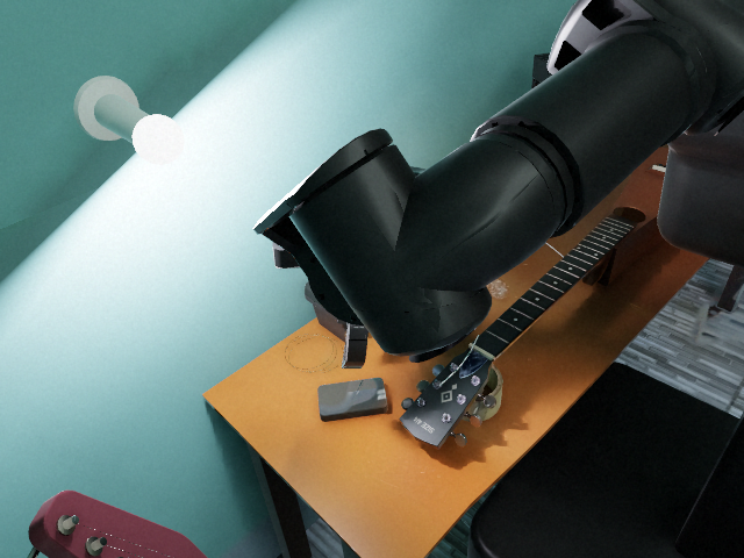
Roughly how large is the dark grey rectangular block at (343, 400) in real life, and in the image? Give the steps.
Real size ≈ 10.5 cm
Opposite edges: (318, 404), (385, 394)
Size in pixels = √((385 − 318)² + (404 − 394)²) = 68 px
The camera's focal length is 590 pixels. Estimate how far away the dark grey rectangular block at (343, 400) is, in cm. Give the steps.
Depth = focal length × real size ÷ size in pixels = 590 × 10.5 ÷ 68 = 91.1 cm
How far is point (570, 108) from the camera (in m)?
0.343
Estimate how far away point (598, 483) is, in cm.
111.9
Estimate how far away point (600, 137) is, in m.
0.342
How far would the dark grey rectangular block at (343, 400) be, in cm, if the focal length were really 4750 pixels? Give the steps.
Depth = focal length × real size ÷ size in pixels = 4750 × 10.5 ÷ 68 = 733.5 cm
